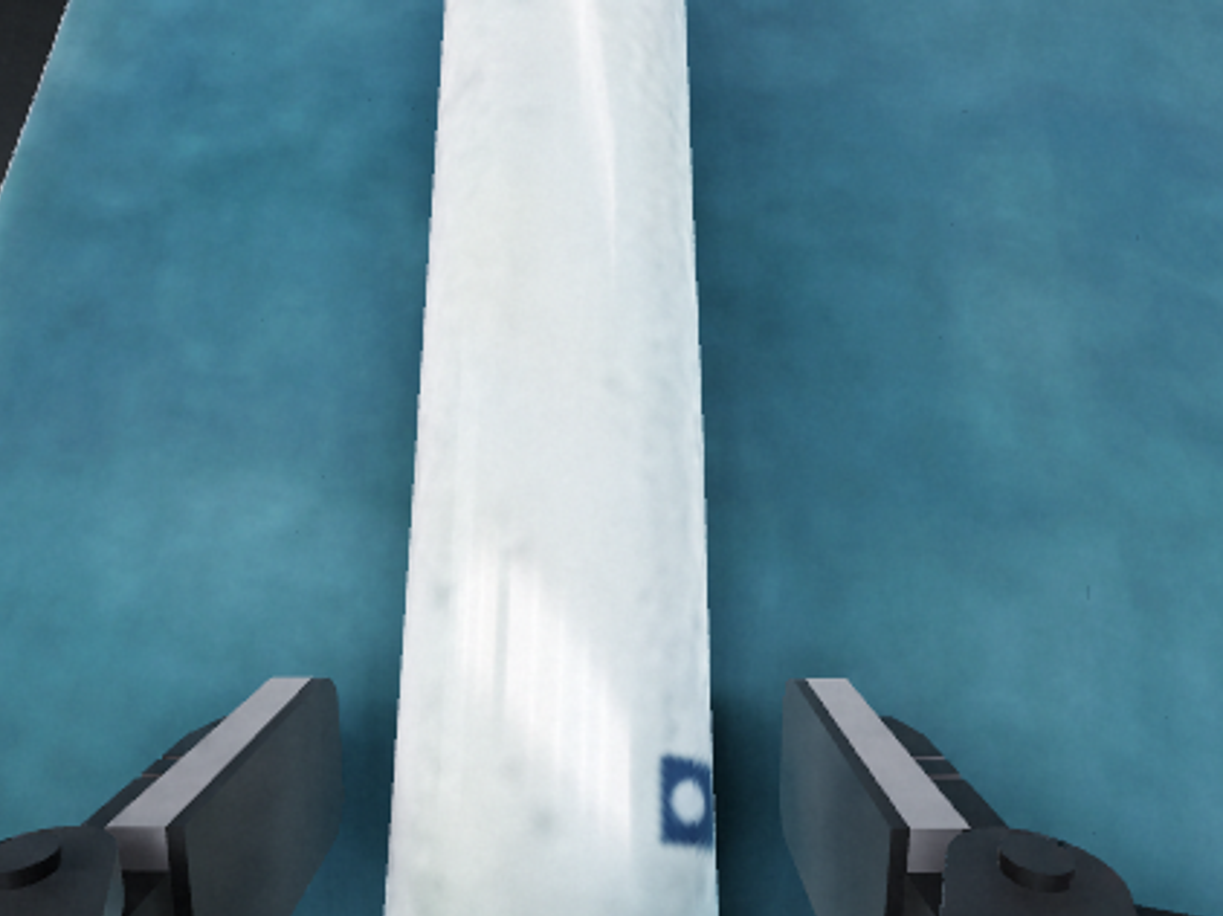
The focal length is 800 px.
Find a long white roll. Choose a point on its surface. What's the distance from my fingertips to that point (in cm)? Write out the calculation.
Where the fingertips would meet: pixel (559, 756), depth ≈ 10.3 cm
Long white roll: pixel (540, 207), depth ≈ 9.9 cm
Ahead = object depth − fingertip depth = 9.9 − 10.3 = -0.4 cm
Right of the fingertips ≈ -0.2 cm
Down from the fingertips ≈ -6.9 cm
Total distance = √(ahead² + right² + down²) = √((-0.4)² + (-0.2)² + (-6.9)²) = 6.9 cm
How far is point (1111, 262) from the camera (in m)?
0.141
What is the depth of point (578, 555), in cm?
8.8
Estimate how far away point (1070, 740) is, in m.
0.120
